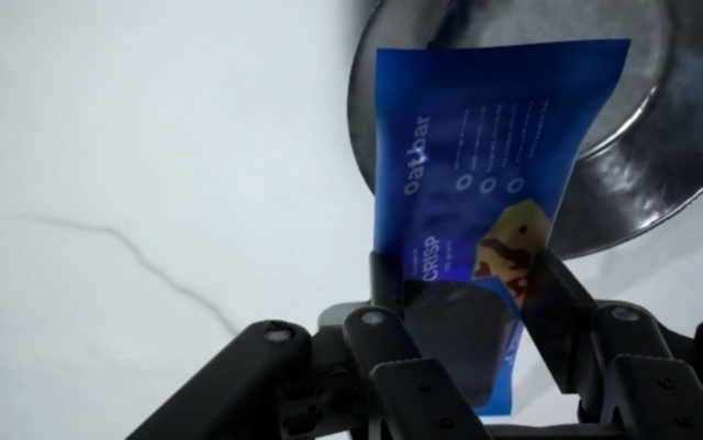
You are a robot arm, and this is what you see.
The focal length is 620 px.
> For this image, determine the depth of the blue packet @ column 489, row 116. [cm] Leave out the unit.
13.0
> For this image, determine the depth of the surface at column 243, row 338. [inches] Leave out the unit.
4.6
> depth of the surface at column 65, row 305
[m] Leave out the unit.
0.284
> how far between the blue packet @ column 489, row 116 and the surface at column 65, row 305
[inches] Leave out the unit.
9.1
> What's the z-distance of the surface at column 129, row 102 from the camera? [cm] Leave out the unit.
21.9
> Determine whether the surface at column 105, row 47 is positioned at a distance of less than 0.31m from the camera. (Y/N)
Y.
